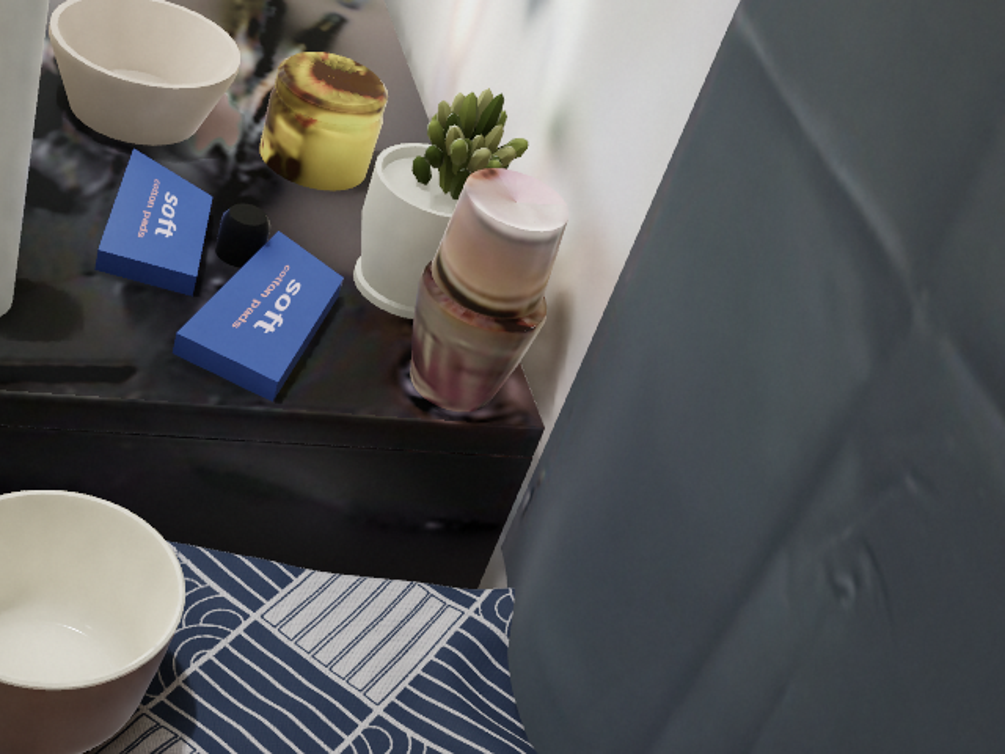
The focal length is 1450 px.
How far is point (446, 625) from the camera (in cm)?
71.2
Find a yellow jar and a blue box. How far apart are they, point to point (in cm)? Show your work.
Yellow jar: pixel (297, 142), depth ≈ 83.8 cm
Blue box: pixel (299, 286), depth ≈ 75.3 cm
Difference across the image ≈ 9.0 cm
Depth difference = 83.8 - 75.3 = 8.5 cm
Total distance = √(difference across the image² + depth difference²) = √(9.0² + 8.5²) = 12.4 cm
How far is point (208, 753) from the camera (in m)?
0.61
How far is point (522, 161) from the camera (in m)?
0.82
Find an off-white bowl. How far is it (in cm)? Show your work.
Pixel: (105, 62)
Opposite edges: (59, 73), (237, 73)
Size in the image = 237 - 59 = 178 px
True size ≈ 9.8 cm
Depth = focal length × true size / size in the image = 1450 × 9.8 / 178 = 79.8 cm
